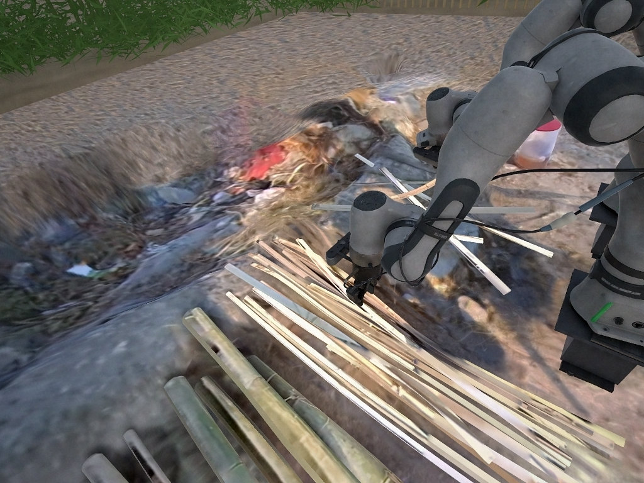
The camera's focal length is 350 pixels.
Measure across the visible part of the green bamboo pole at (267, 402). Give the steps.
Real size: about 6.4 cm
Edges: (258, 411), (277, 393)
Apparent size = sqrt((277 - 258)^2 + (411 - 393)^2) = 26 px
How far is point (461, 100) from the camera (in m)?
1.131
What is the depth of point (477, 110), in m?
0.554
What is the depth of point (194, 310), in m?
1.101
